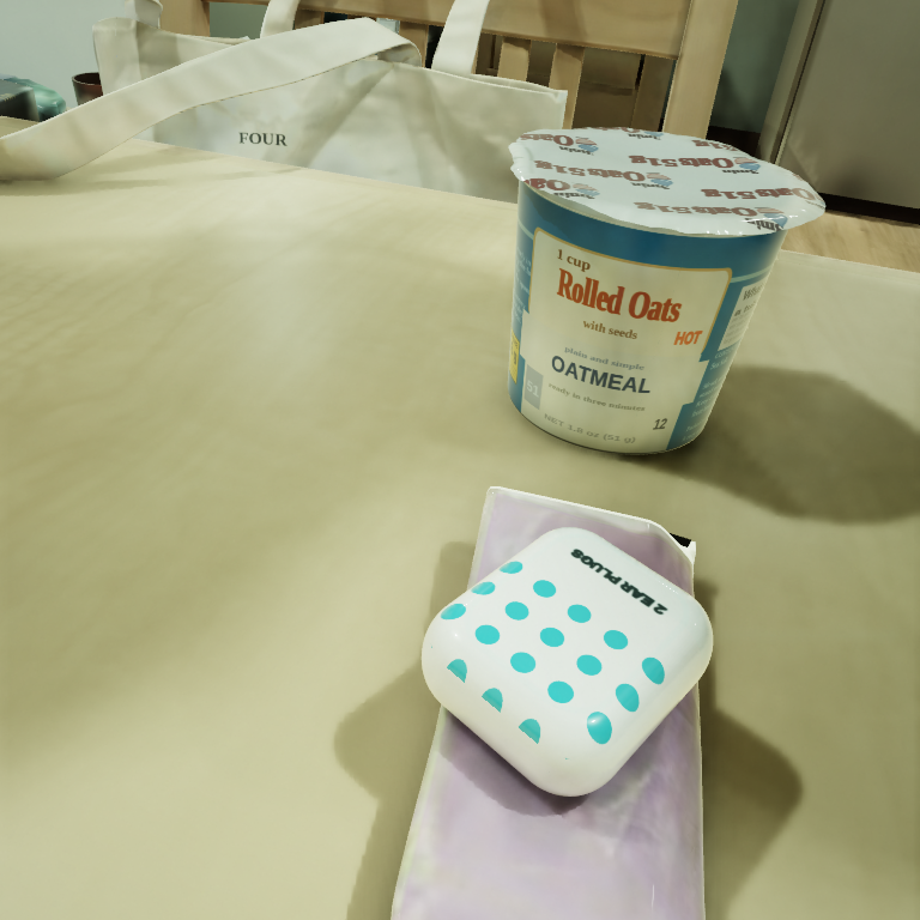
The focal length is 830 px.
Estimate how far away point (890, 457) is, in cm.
29.0
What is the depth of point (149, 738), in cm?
17.4
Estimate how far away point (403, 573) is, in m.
0.221
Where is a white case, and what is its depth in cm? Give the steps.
Position in the image: (573, 606)
Edges: (483, 578), (655, 728)
Size in the image = sqrt((655 - 483)^2 + (728 - 578)^2) = 228 px
True size: about 4.2 cm
Distance = focal length * true size / size in the image = 830 * 4.2 / 228 = 15.3 cm
